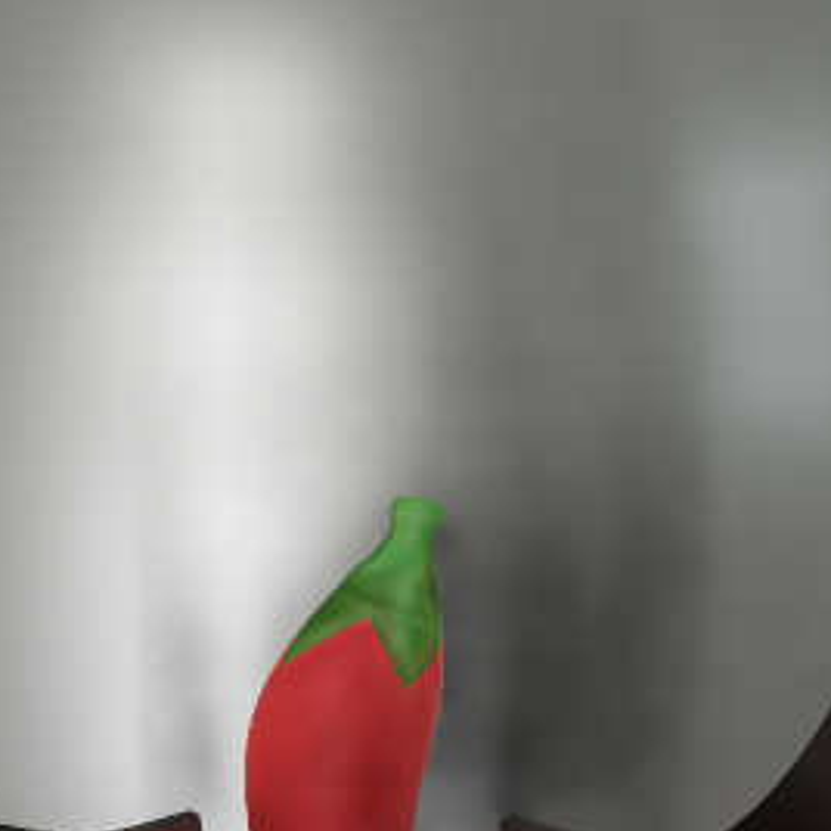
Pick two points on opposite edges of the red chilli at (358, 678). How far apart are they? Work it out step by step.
Physical size: about 3.1 cm
Endpoints: (275, 663), (439, 693)
Size in the image = sqrt((439 - 275)^2 + (693 - 663)^2) = 167 px
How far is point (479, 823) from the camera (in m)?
0.153
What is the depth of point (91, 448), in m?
0.156
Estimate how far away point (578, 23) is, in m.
0.165
